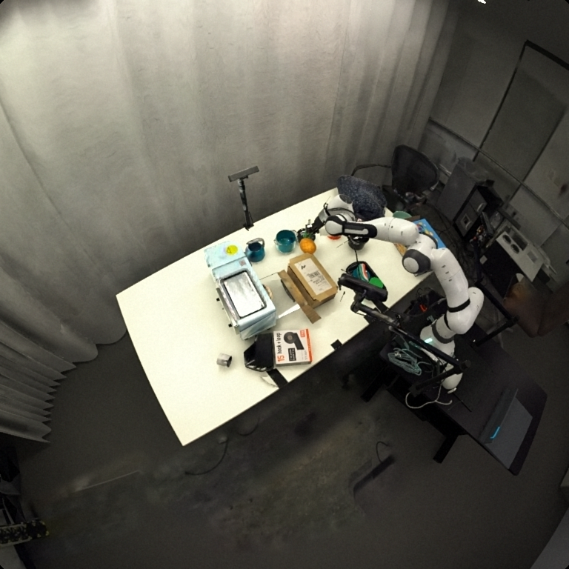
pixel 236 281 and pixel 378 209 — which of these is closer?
pixel 236 281

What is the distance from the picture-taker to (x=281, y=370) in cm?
122.7

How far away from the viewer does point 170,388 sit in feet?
3.762

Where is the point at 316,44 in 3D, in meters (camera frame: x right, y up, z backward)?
(0.181, 1.349, -1.125)

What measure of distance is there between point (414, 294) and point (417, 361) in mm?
1276

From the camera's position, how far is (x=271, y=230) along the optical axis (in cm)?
166.8

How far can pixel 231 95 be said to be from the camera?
3.791ft

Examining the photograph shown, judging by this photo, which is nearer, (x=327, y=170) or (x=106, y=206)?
(x=106, y=206)

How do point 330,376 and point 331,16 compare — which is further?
point 330,376

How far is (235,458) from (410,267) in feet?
5.380

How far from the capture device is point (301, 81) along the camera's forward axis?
51.15 inches

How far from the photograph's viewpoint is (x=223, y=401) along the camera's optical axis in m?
1.136

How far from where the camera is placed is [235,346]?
127.8cm

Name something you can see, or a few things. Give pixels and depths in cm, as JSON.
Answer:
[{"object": "light blue toaster oven", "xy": [244, 304], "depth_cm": 117.3}, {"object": "office chair", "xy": [419, 169], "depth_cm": 213.7}, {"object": "brown cardboard box", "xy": [307, 271], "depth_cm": 136.9}, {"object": "teal pot", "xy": [287, 242], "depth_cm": 161.8}]

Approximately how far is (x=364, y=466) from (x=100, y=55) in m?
2.726

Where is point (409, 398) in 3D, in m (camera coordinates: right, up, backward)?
(0.878, -0.805, -1.688)

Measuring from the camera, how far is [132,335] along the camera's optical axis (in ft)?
4.151

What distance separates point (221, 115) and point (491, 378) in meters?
2.073
